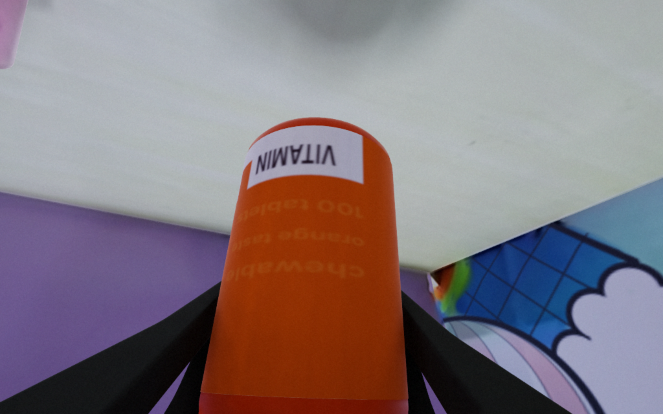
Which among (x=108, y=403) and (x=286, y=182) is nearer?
(x=108, y=403)

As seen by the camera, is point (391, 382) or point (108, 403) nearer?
point (108, 403)

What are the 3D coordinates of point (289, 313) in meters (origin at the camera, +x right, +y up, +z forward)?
(-0.009, -0.023, 0.072)

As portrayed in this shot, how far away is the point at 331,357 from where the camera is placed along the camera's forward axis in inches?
2.71

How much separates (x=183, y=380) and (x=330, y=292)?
0.170 ft

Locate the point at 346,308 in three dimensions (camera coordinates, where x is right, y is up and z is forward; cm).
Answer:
(0.3, -2.3, 7.4)

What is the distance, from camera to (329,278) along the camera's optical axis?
0.076 m

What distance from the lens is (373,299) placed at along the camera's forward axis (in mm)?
79

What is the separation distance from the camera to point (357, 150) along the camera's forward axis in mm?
97

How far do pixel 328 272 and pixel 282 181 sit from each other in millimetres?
29

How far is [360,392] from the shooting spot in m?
0.068

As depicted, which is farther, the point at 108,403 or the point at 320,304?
the point at 320,304

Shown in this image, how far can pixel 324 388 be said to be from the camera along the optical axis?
0.066 meters

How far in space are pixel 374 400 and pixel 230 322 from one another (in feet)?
0.119

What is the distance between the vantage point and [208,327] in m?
0.087

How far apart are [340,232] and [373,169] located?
0.084 feet

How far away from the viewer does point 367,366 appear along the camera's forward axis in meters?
0.071

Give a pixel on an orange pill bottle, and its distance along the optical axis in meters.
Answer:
(333, 345), 0.070 meters
